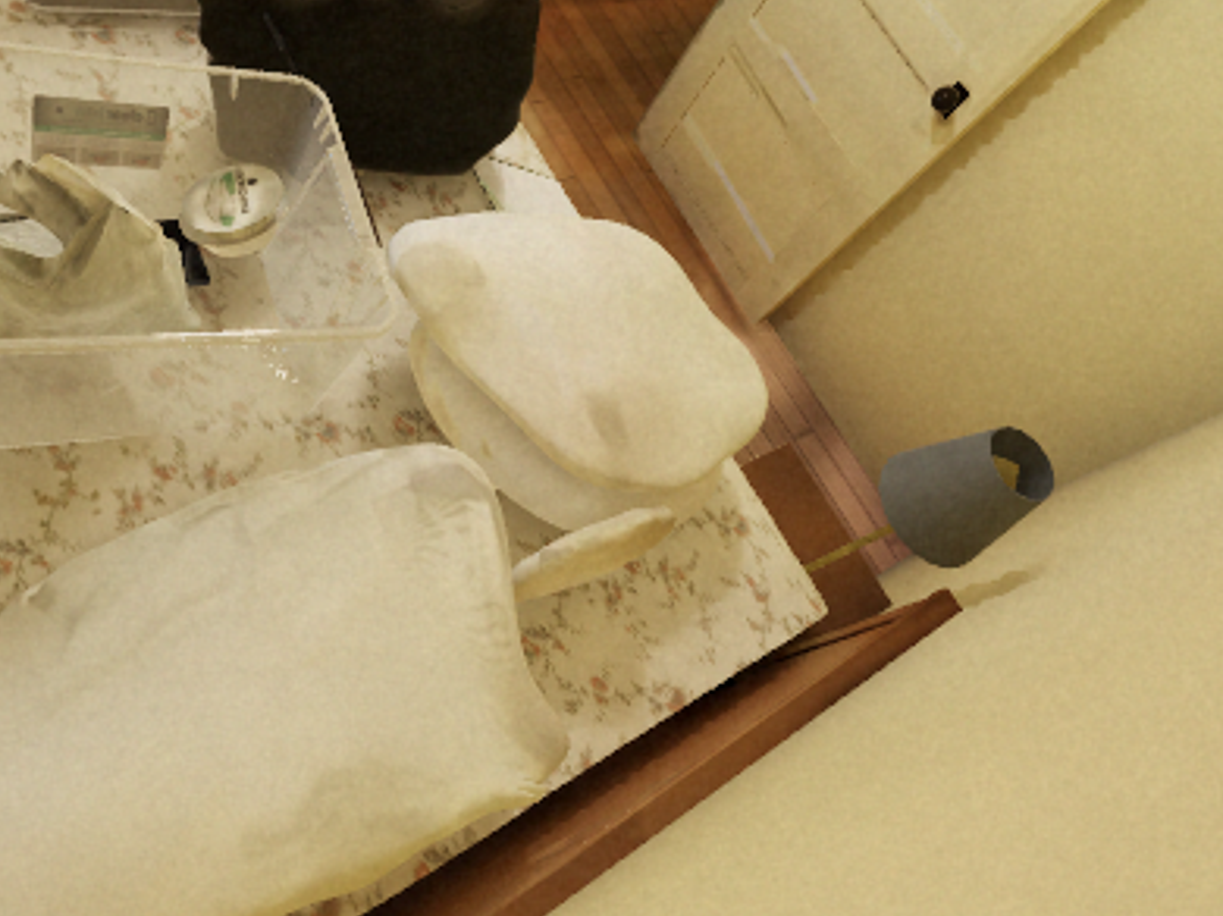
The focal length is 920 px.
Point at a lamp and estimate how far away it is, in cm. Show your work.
Location: (1008, 475)
Edge pixels: (910, 448), (940, 567)
Size in pixels = √((940 - 910)² + (567 - 448)²) = 123 px
Physical size ≈ 17.1 cm
Distance = focal length · physical size / size in pixels = 920 · 17.1 / 123 = 127.9 cm
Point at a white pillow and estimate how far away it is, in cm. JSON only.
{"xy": [105, 723], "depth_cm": 83.9}
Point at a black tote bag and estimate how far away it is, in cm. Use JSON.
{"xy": [440, 48], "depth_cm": 125.6}
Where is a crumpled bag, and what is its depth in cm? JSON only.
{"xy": [83, 271], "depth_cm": 84.0}
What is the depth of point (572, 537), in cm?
109.8
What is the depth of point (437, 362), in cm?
122.3
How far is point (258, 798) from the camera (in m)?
0.78
